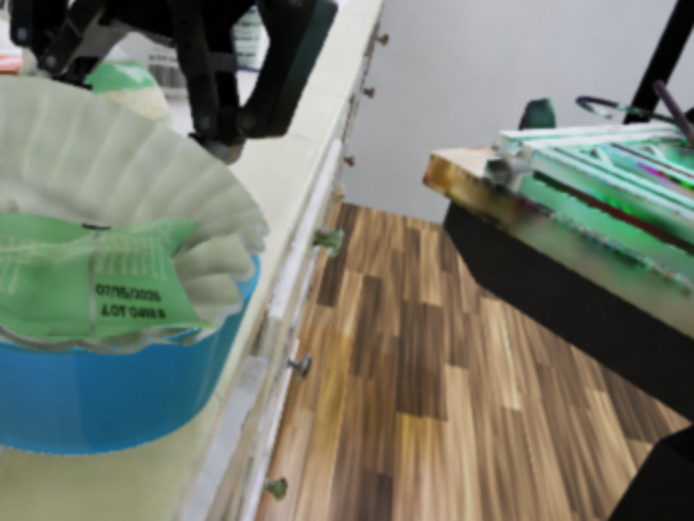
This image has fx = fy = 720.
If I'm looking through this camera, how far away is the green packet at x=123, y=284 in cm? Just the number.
18.1
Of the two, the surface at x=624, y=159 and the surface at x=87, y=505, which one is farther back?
surface at x=624, y=159
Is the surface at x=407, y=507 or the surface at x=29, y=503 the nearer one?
surface at x=29, y=503
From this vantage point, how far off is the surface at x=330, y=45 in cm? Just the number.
86.8
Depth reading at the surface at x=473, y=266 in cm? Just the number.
69.3
